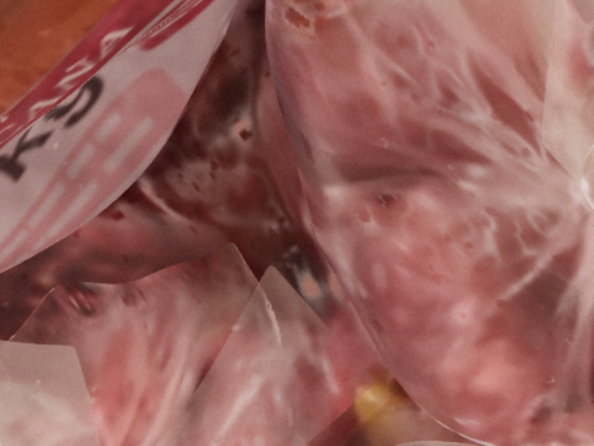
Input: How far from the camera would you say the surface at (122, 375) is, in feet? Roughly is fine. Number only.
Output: 5
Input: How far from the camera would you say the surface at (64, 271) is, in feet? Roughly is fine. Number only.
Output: 5
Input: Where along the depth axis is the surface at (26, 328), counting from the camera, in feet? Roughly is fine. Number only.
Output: 5
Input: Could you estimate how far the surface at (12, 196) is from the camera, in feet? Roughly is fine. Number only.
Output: 5
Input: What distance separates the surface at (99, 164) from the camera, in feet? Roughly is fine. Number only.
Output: 5
